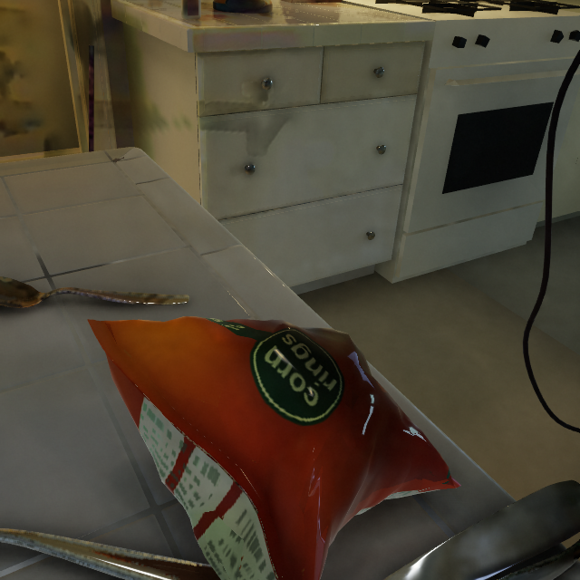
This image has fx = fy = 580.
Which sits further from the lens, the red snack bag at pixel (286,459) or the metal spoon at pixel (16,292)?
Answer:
It's the metal spoon.
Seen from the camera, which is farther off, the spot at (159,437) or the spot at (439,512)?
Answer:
The farther one is the spot at (439,512).
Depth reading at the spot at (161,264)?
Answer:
Approximately 17.1 inches.
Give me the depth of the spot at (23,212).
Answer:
It's roughly 19.6 inches from the lens.
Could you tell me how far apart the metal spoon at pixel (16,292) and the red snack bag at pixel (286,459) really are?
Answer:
About 10.6 inches.
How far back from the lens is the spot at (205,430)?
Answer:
The depth is 8.2 inches.
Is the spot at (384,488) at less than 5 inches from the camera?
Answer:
No
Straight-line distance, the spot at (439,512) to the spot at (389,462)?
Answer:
It comes to 2.2 inches.
